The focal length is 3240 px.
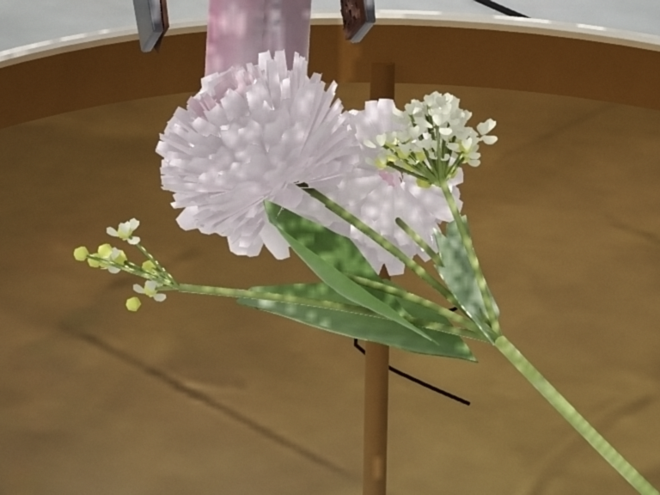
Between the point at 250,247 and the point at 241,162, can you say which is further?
the point at 250,247

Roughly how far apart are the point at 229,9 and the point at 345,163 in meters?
0.163

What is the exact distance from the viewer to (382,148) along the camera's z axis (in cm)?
114.0

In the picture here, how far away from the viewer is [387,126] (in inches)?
46.35

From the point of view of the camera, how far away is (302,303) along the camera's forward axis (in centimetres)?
108.7

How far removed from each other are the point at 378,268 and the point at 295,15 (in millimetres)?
125

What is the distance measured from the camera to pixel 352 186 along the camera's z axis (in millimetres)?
1161

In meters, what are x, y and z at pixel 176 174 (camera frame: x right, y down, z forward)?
(-0.052, -0.025, 1.104)

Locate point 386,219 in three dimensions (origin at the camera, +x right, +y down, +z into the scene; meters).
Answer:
(0.020, -0.010, 1.165)

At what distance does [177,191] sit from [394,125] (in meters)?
0.086

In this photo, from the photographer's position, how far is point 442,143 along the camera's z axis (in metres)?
1.135

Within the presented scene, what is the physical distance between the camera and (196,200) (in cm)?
109.6

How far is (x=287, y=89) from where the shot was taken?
1.089 m

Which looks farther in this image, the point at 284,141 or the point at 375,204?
the point at 375,204

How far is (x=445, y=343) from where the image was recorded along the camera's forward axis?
1.129 m

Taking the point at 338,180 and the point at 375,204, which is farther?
the point at 375,204

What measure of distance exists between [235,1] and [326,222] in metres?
0.128
